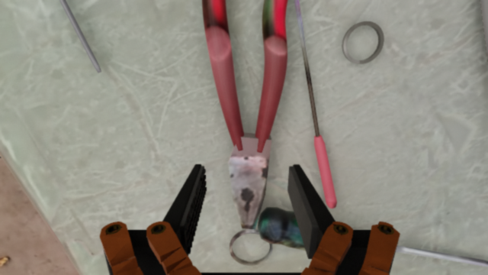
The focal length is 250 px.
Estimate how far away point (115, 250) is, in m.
0.10
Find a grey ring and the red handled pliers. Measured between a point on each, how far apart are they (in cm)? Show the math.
Grey ring: pixel (344, 47), depth ≈ 18.7 cm
Red handled pliers: pixel (249, 151), depth ≈ 20.5 cm
Offset in the image plane ≈ 10.6 cm
Depth offset = 20.5 − 18.7 = 1.8 cm
Straight-line distance = √(offset in the image plane² + depth offset²) = √(10.6² + 1.8²) = 10.8 cm
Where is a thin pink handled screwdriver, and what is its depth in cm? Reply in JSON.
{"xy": [320, 145], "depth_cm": 20.8}
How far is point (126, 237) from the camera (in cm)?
10.1
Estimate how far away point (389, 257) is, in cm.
9.1
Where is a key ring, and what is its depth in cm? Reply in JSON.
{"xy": [261, 261], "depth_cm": 25.8}
